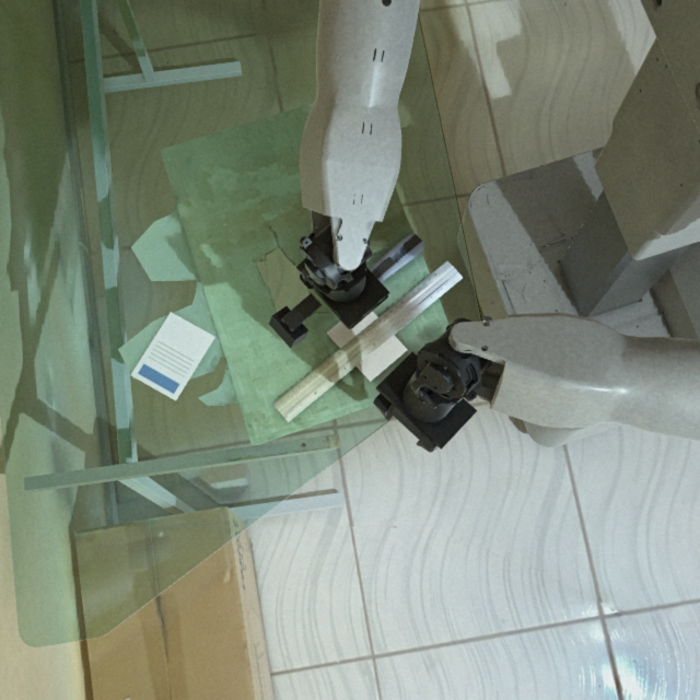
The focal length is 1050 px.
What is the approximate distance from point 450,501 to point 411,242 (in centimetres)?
80.6

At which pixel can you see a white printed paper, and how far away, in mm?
(177,348), 1388 mm

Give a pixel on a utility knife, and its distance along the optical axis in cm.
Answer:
(413, 249), 141.1 cm

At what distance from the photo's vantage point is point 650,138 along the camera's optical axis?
4.405 feet

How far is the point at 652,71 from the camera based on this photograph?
127.8 cm

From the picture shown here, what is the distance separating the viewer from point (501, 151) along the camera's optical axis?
226.3 cm

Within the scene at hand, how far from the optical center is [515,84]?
230.3 centimetres

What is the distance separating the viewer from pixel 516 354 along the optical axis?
41.14 inches

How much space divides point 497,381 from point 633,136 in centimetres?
46.6

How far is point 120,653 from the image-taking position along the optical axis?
1.643 meters

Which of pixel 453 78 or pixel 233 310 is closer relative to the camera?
pixel 233 310

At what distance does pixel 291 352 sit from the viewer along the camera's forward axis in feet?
4.547

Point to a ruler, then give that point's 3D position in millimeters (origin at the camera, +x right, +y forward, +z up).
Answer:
[385,328], at (47, 1389, 28)

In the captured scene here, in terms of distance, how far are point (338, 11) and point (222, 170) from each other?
41.8 centimetres

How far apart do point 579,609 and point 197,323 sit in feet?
3.436

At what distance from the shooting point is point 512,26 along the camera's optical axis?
2339 millimetres

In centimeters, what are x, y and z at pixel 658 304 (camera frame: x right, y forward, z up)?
(57.0, 193.0, 8.4)

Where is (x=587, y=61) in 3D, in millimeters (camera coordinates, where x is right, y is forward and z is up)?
(527, 2318, 639)

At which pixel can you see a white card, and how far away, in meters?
[380, 361], 1.381 meters

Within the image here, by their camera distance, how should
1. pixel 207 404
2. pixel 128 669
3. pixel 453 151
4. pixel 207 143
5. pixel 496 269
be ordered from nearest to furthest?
pixel 207 404
pixel 207 143
pixel 128 669
pixel 496 269
pixel 453 151

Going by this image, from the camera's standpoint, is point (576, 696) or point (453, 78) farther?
point (453, 78)
